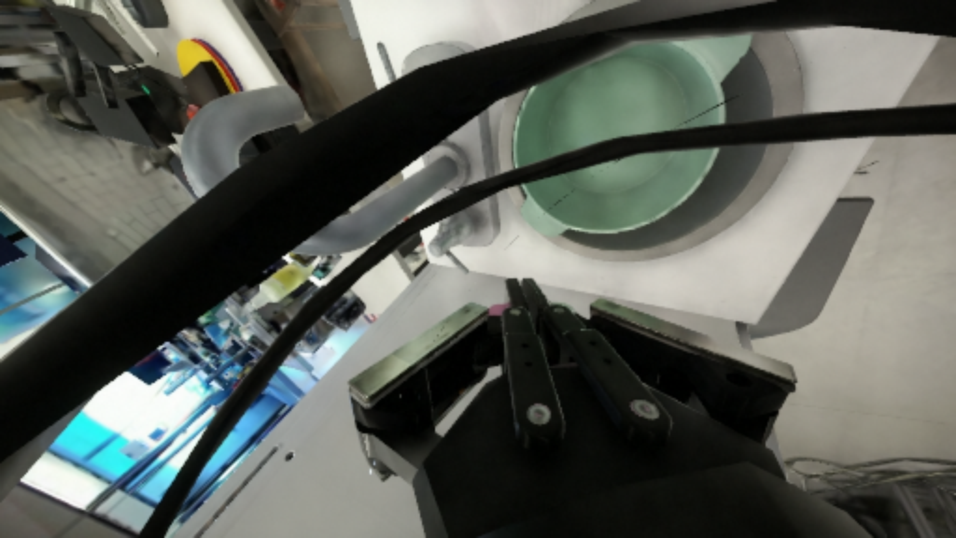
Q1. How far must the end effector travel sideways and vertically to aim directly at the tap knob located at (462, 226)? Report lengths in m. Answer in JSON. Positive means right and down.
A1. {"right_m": -0.033, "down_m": -0.019}

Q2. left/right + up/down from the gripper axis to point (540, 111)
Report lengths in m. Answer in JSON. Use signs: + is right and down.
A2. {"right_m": 0.025, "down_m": -0.104}

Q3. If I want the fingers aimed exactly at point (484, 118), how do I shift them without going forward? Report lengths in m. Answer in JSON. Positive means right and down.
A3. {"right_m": -0.015, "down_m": -0.099}

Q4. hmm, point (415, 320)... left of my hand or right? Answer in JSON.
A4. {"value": "left"}

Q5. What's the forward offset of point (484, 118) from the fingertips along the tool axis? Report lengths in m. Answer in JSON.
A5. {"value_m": 0.081}

